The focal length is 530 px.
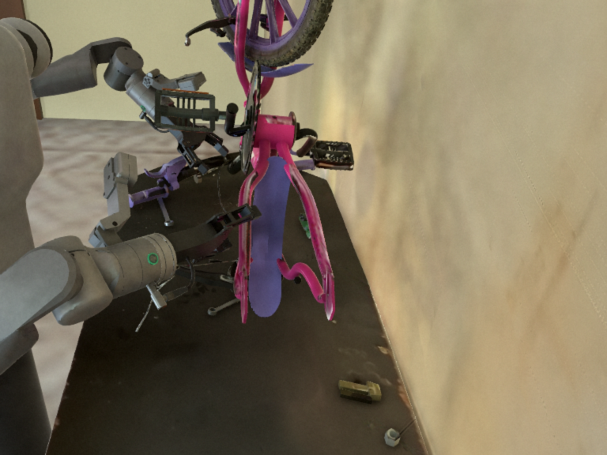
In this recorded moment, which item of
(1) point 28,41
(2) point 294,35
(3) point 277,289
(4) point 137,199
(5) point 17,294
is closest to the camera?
(5) point 17,294

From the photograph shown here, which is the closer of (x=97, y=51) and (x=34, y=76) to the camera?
(x=34, y=76)

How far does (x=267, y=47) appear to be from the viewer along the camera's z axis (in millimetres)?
1127

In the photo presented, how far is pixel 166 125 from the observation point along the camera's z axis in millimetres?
736

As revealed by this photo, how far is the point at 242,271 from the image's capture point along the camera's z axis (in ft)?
2.303

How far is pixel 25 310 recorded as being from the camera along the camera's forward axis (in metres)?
0.477

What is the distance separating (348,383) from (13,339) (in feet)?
1.793

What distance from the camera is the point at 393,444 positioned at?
79.2 centimetres

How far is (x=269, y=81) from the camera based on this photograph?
123.7cm

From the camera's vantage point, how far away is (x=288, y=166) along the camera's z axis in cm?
85.7

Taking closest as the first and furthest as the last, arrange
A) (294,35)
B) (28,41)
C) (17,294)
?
(17,294), (28,41), (294,35)

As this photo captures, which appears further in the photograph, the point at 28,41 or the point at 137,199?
the point at 137,199

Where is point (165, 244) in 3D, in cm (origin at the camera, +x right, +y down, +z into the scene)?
(-15.9, 2.0, 60.7)

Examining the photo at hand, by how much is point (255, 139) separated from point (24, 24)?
38.3cm

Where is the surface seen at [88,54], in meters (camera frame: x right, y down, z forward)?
(-0.422, -0.341, 1.035)

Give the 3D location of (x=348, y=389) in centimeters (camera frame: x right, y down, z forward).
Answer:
(7.5, 26.9, 87.3)

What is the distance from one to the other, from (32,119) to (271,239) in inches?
16.26

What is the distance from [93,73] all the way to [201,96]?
416 mm

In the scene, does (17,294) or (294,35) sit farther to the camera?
(294,35)

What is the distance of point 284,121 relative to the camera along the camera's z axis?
2.896ft

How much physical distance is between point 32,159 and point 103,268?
0.913 feet

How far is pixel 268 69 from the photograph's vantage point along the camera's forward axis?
1214 millimetres

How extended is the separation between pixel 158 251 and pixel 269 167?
0.317m
